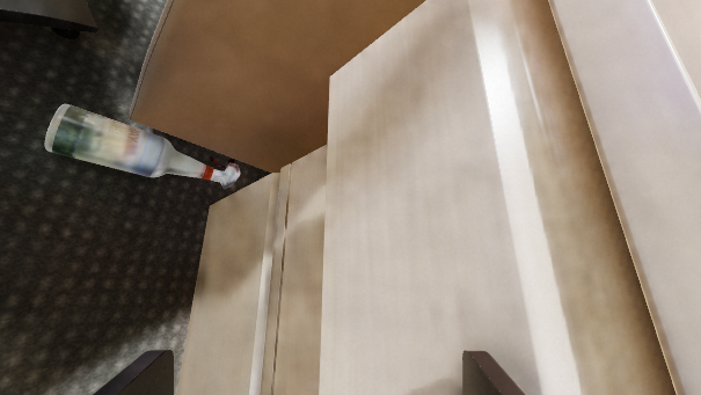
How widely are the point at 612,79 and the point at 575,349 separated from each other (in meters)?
0.08

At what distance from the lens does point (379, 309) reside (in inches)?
4.39

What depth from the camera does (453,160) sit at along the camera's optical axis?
0.335ft

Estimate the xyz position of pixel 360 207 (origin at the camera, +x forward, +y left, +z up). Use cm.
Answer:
(13.2, -0.5, -0.5)

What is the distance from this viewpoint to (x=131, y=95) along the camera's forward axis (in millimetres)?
528

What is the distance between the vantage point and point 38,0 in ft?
1.31

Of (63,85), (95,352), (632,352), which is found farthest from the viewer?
(63,85)

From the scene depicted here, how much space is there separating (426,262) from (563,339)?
43 mm

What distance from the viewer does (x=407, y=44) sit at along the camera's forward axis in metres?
0.13

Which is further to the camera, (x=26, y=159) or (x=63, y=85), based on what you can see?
(x=63, y=85)

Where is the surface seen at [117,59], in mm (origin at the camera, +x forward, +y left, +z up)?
(522, 494, 292)

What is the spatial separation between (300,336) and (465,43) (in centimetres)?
25.3

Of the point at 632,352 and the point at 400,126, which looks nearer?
the point at 632,352

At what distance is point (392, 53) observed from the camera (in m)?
0.14

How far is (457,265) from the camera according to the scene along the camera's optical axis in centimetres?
9.3

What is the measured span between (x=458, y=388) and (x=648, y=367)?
0.05 meters

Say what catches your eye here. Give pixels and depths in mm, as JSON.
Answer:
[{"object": "spray bottle", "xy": [134, 151], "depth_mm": 450}, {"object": "drawer", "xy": [234, 265], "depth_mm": 374}]

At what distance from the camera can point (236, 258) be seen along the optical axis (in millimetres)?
373
